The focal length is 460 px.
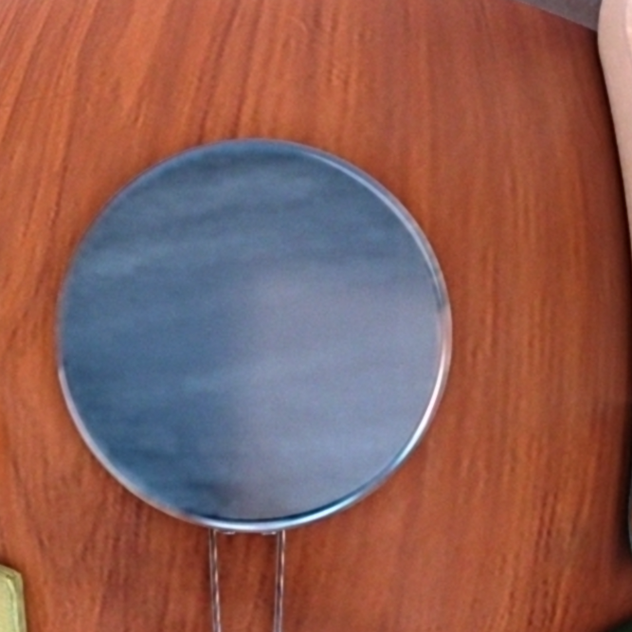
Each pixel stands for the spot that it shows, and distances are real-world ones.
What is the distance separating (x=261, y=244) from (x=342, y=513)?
74 millimetres

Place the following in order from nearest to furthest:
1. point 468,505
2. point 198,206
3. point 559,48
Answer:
1. point 198,206
2. point 468,505
3. point 559,48

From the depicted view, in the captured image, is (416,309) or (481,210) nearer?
(416,309)

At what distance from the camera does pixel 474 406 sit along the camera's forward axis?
12.4 cm

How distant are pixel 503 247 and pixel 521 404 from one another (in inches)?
1.83

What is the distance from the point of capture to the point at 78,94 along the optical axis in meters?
0.126

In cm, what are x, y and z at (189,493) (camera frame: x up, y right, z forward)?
(-3.6, -2.5, 8.6)

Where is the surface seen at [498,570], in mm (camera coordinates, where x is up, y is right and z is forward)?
(-76, 57, 119)

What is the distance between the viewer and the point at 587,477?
125 mm

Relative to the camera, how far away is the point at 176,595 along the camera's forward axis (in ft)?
0.358

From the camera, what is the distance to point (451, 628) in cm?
11.5

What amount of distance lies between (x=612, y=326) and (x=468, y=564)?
8.8 cm

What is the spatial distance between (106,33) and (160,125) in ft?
0.161

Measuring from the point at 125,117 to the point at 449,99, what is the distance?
4.06 inches

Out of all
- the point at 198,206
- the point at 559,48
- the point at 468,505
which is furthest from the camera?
the point at 559,48

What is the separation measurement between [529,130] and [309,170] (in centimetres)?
9.1

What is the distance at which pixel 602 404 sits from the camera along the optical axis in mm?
129

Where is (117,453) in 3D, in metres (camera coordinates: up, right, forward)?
(-0.028, -0.040, 0.086)

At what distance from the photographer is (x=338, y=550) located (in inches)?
4.54

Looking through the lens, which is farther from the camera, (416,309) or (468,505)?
(468,505)

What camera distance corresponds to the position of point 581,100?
14.4 centimetres

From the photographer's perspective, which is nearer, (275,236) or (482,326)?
(275,236)

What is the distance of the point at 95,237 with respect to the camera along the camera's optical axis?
0.091 meters
